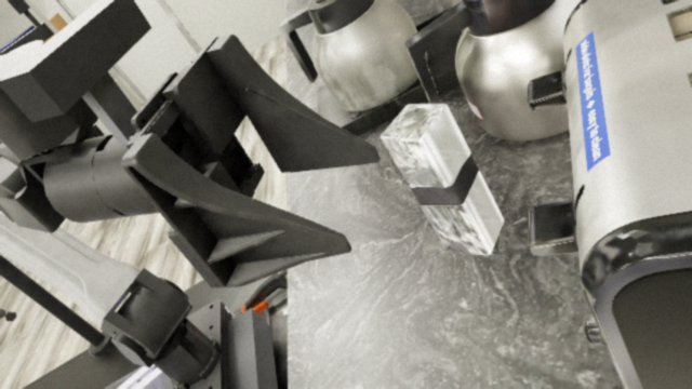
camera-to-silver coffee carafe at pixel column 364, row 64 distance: 773 mm
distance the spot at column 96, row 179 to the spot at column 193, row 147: 65 mm
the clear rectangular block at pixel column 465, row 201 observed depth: 480 mm
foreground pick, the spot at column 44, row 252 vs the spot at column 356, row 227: the spot at column 44, row 252
